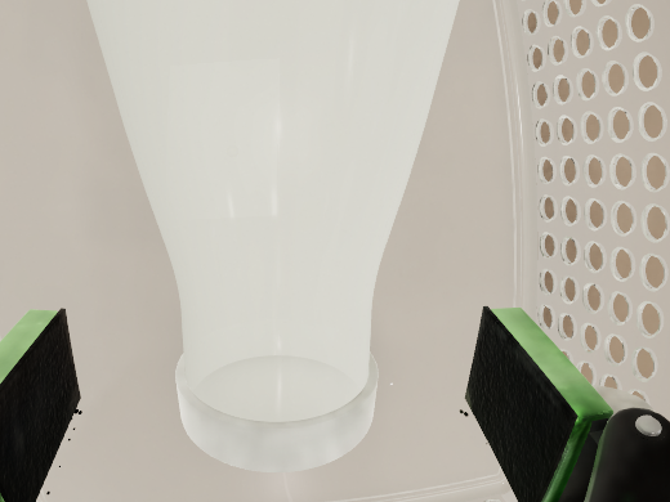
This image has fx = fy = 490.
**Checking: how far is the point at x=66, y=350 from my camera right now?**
3.4 inches

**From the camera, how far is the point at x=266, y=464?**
4.1 inches

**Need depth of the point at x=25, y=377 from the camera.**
2.6 inches

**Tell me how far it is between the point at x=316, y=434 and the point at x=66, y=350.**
2.2 inches

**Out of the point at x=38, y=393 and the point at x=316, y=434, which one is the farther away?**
The point at x=316, y=434

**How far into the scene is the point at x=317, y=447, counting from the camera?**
4.1 inches

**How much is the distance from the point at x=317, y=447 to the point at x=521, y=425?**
1.9 inches

